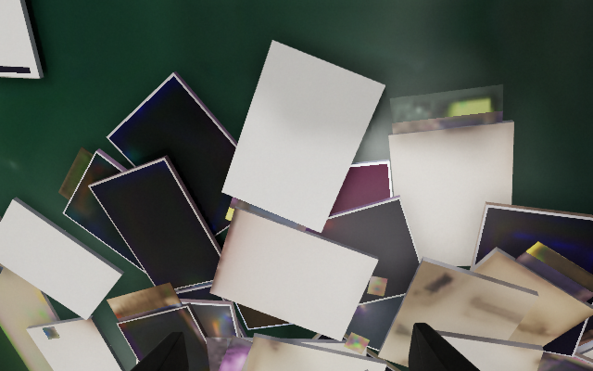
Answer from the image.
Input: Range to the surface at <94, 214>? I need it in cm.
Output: 20.5 centimeters or so.
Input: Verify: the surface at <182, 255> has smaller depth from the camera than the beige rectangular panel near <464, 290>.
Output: No.
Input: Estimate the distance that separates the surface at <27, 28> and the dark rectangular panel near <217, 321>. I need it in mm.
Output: I get 150 millimeters.
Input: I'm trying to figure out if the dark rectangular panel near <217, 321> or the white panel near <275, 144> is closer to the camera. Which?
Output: The white panel.
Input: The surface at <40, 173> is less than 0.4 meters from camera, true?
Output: Yes.
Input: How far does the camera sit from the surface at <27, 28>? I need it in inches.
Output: Around 6.6 inches.
